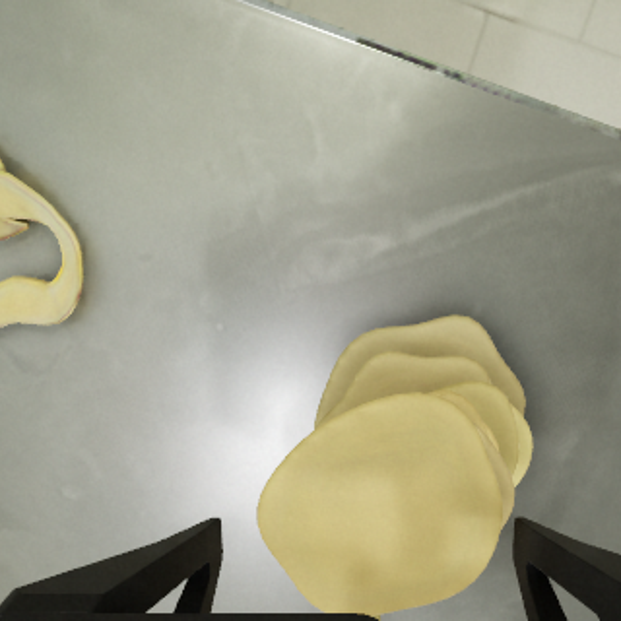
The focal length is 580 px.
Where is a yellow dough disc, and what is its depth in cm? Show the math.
Location: (396, 484)
Endpoints: (272, 554), (492, 466)
Span in pixels = √((492 - 272)² + (554 - 466)²) = 237 px
Actual span ≈ 7.7 cm
Distance = focal length · actual span / span in pixels = 580 · 7.7 / 237 = 18.8 cm
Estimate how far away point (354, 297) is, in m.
0.21
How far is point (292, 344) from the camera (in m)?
0.21
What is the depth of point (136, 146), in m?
0.20
